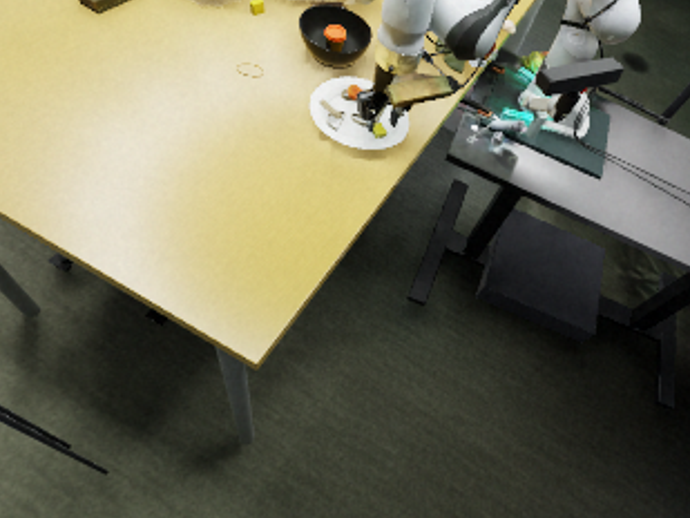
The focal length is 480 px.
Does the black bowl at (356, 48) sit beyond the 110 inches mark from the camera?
no
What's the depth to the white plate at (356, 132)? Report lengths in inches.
44 inches
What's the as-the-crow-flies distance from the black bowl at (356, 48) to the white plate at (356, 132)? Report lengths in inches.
11 inches
